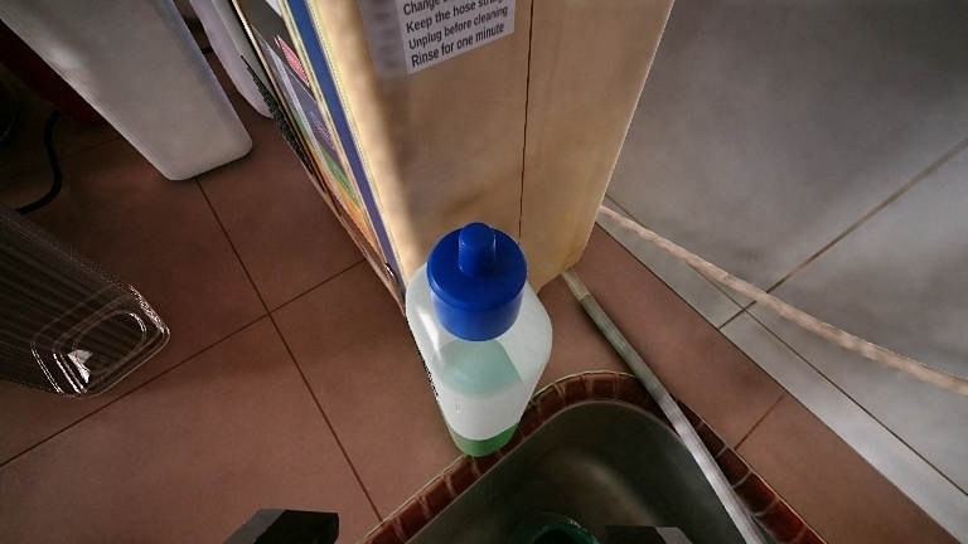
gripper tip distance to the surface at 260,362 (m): 0.283
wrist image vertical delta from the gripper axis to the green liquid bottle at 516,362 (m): up: 0.031
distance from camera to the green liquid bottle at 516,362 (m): 0.127
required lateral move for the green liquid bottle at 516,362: right
